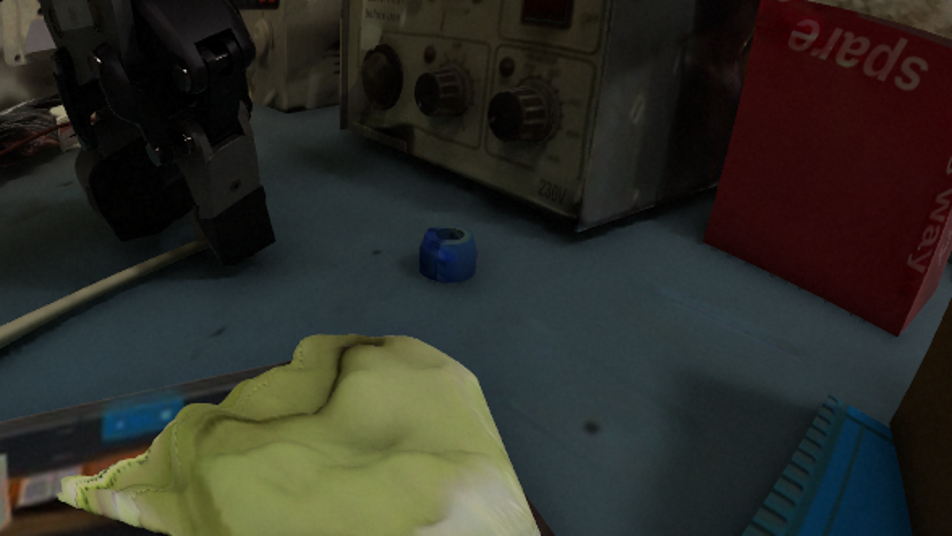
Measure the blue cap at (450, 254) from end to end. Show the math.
True span: about 2.0 cm
Edge pixels: (419, 254), (477, 254)
Apparent span = 477 - 419 = 58 px
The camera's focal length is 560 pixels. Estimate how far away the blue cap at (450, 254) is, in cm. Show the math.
Depth = focal length * true span / apparent span = 560 * 2.0 / 58 = 19.3 cm
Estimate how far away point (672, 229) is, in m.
0.257
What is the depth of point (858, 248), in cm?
19.4
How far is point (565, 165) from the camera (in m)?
0.217
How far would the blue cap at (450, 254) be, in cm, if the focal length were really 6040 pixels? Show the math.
Depth = focal length * true span / apparent span = 6040 * 2.0 / 58 = 208.3 cm
